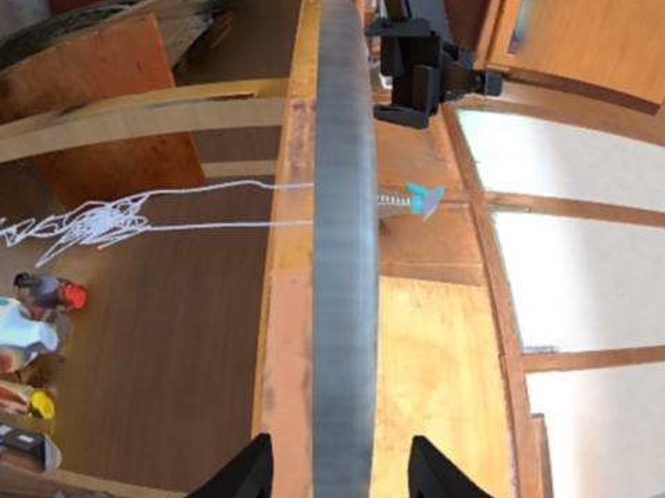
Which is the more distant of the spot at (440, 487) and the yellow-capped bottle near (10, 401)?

The yellow-capped bottle near (10, 401).

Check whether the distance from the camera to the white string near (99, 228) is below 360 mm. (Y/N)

Y.

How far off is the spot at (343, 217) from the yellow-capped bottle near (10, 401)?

About 677 mm.

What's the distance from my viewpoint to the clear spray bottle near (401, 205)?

About 666 mm.

